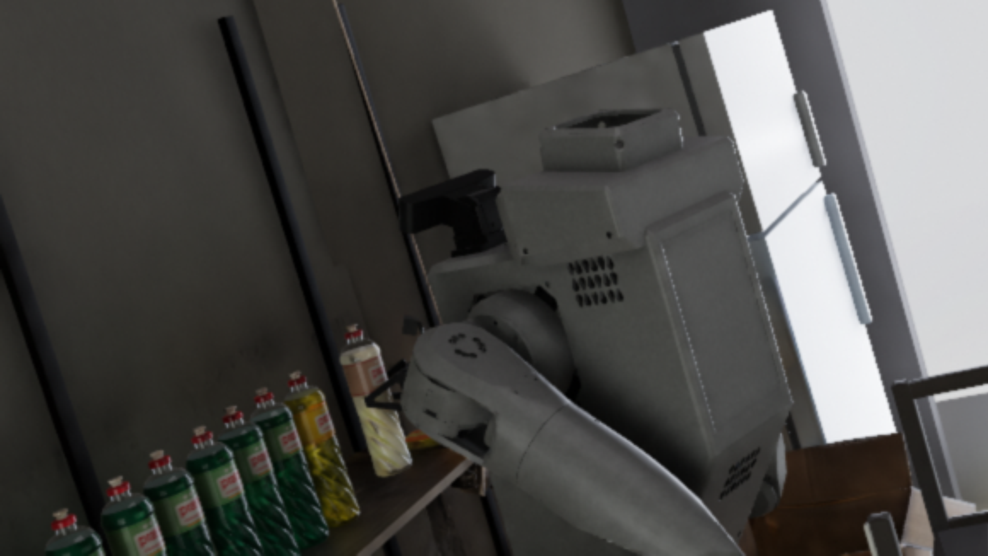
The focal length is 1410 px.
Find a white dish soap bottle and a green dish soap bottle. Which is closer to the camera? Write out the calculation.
White dish soap bottle: pixel (372, 376), depth ≈ 217.0 cm
Green dish soap bottle: pixel (132, 524), depth ≈ 168.9 cm
Depths: 168.9 < 217.0
Answer: green dish soap bottle
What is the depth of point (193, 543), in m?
1.79
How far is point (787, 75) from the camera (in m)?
3.46
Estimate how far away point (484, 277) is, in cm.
178.6
